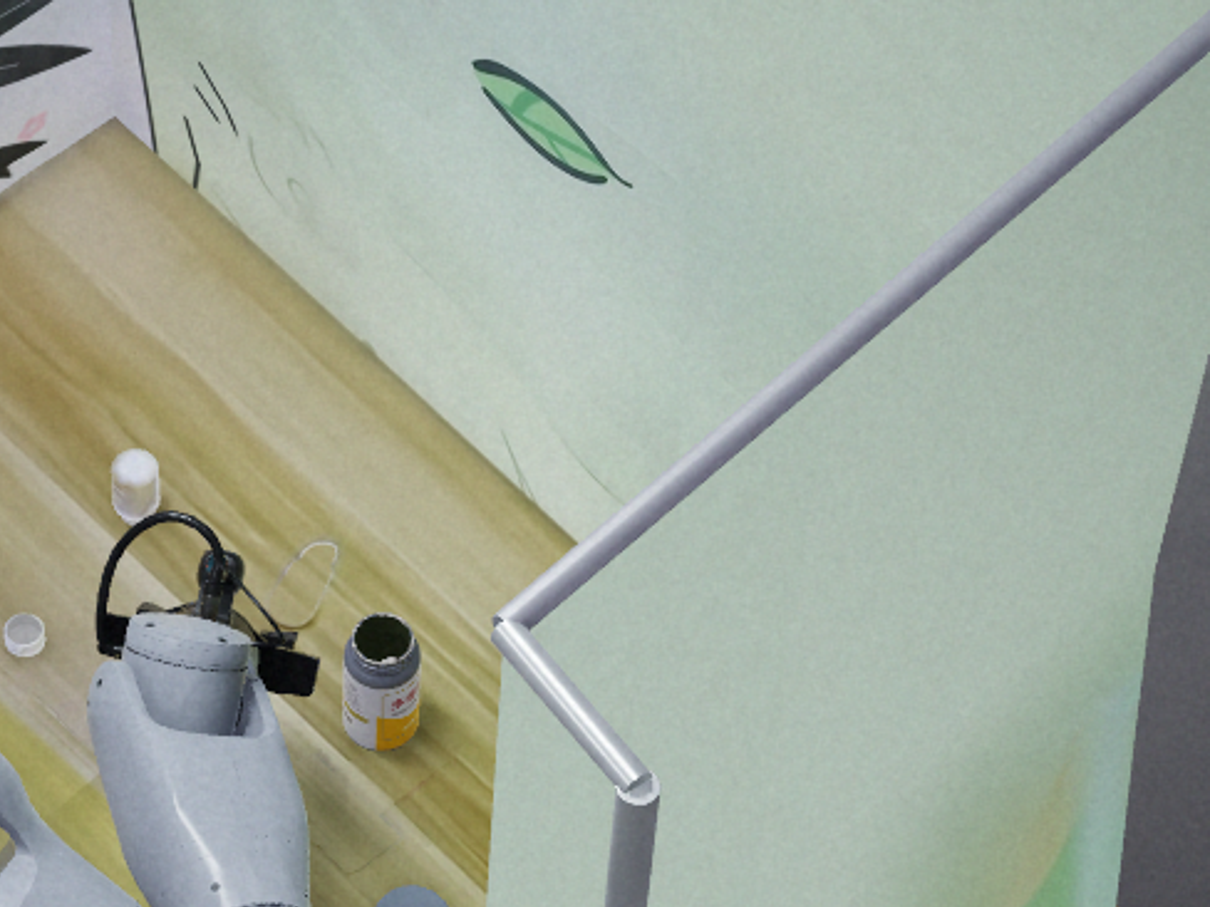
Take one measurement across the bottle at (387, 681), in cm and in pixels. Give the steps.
Real size ≈ 5.2 cm
Endpoints: (342, 681), (420, 681)
Size in the image = 420 - 342 = 78 px
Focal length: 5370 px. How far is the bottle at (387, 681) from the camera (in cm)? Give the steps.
Distance = focal length × real size / size in the image = 5370 × 5.2 / 78 = 358.0 cm
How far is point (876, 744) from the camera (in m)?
2.954
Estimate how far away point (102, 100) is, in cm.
387.8
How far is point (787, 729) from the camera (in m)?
2.821
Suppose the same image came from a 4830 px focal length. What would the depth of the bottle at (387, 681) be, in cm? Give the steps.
Distance = focal length × real size / size in the image = 4830 × 5.2 / 78 = 322.0 cm
